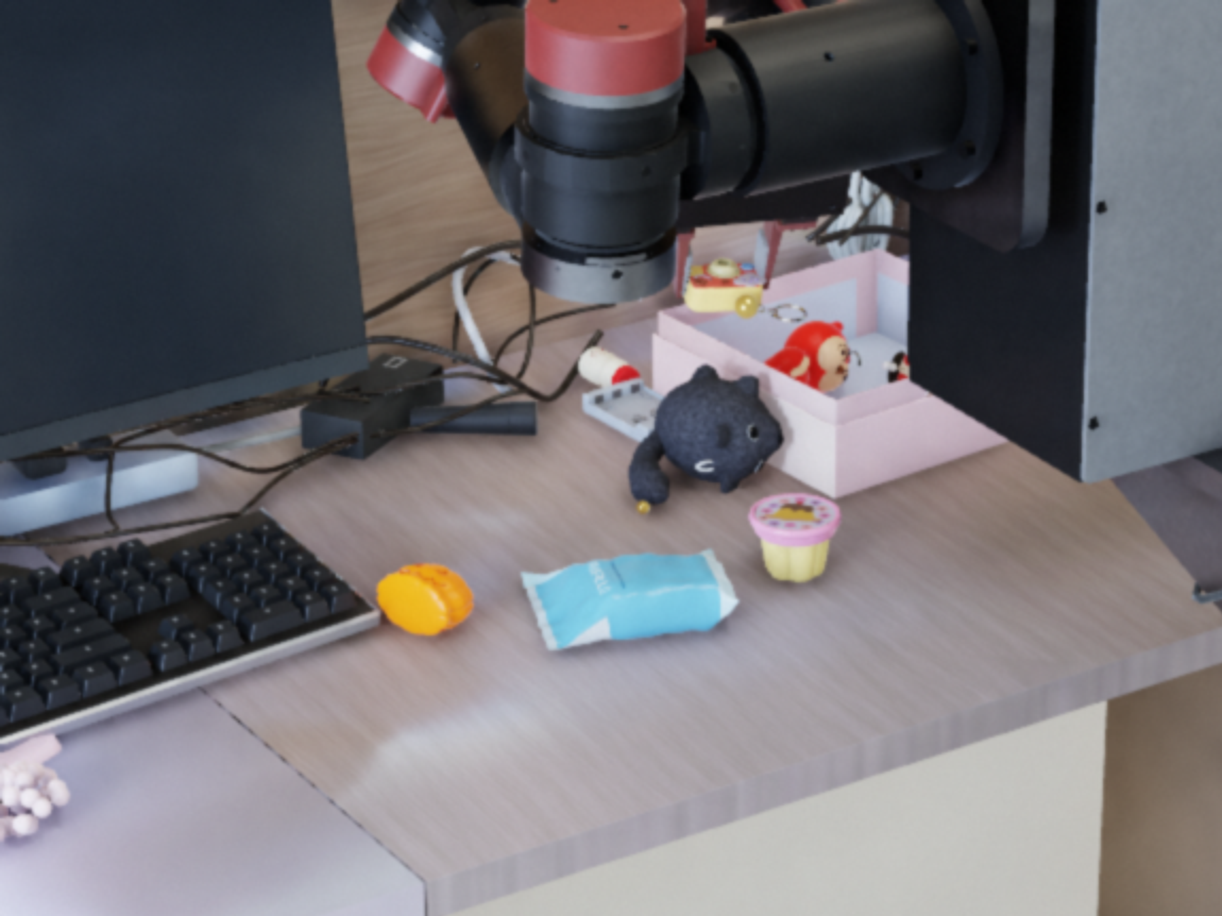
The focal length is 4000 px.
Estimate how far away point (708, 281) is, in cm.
261.5
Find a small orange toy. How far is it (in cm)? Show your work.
Position in the image: (419, 602)
Edge pixels: (389, 617), (463, 580)
Size in pixels = √((463 - 389)² + (617 - 580)²) = 83 px
Physical size ≈ 5.1 cm
Distance from the camera = focal length · physical size / size in pixels = 4000 · 5.1 / 83 = 245.8 cm
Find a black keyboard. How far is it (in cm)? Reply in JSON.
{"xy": [156, 632], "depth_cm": 237.1}
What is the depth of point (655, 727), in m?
2.30
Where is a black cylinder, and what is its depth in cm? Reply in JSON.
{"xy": [479, 423], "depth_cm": 266.6}
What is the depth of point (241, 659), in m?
2.36
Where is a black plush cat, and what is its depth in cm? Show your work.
Position in the image: (698, 432)
Edge pixels: (634, 497), (758, 394)
Size in pixels = √((758 - 634)² + (497 - 394)²) = 161 px
Physical size ≈ 10.7 cm
Distance from the camera = focal length · physical size / size in pixels = 4000 · 10.7 / 161 = 265.8 cm
